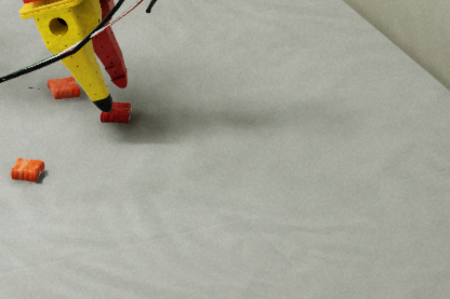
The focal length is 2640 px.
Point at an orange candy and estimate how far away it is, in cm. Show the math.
Location: (28, 171)
Endpoints: (11, 168), (42, 171)
Size in pixels = √((42 − 11)² + (171 − 168)²) = 31 px
Actual size ≈ 2.2 cm
Depth = focal length × actual size / size in pixels = 2640 × 2.2 / 31 = 187.4 cm
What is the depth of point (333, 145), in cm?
198.1
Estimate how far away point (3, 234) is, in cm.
185.1
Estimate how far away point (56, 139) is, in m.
1.979
